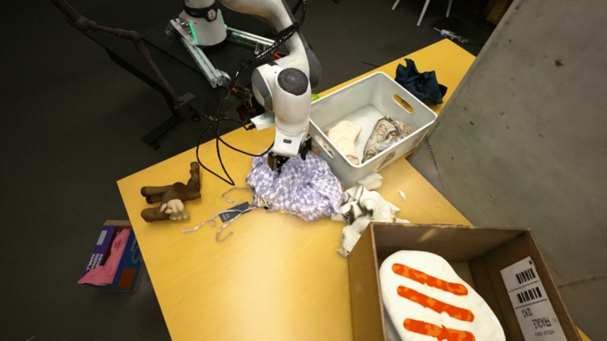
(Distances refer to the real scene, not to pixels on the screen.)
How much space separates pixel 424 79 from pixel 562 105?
614 millimetres

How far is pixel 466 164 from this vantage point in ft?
2.599

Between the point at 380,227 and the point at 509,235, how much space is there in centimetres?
30.3

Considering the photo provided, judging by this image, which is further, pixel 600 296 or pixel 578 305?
pixel 578 305

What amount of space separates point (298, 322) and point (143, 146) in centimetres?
172.1

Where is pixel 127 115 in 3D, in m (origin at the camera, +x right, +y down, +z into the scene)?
(-1.338, -0.421, 2.033)

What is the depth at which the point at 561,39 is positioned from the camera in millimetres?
498

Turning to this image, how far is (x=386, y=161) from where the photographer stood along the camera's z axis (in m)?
0.920

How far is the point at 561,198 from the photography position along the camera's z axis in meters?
0.619

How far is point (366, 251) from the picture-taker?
0.591m

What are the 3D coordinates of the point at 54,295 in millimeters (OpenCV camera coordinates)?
(-1270, 639, 1365)

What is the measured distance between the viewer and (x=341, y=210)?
32.74 inches

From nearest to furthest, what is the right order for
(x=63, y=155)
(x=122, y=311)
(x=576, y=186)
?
(x=576, y=186), (x=122, y=311), (x=63, y=155)

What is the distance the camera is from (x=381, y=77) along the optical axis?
1028 mm

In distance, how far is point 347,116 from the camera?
43.49 inches

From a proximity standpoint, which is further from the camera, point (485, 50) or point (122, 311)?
point (122, 311)

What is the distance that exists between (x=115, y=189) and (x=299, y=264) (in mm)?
1500

